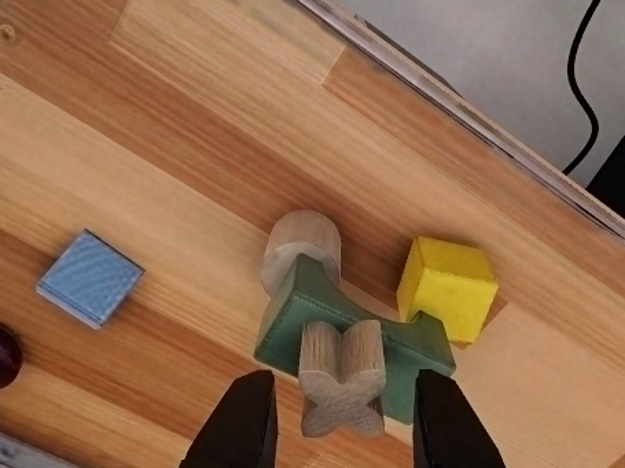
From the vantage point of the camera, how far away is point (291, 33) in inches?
7.62

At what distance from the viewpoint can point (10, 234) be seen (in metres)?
0.233

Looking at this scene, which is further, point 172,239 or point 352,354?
point 172,239

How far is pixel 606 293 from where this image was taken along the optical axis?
0.228 metres

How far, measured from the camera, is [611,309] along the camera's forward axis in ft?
0.759

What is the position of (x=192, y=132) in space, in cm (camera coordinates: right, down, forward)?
(-4.4, -3.8, 21.0)

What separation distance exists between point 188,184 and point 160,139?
20 millimetres

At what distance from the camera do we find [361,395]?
0.152 metres

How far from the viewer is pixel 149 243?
23.1cm

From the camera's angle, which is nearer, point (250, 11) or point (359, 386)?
point (359, 386)

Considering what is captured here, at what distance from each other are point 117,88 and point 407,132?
10.6 cm

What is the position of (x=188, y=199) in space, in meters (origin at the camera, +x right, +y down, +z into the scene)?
(-0.048, -0.013, 0.222)

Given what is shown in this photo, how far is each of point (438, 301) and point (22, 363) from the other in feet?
0.617

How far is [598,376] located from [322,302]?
0.513ft

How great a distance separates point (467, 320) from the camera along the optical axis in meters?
0.204

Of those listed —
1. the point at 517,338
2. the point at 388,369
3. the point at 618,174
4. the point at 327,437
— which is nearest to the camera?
the point at 388,369

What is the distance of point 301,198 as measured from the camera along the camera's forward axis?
0.717 ft

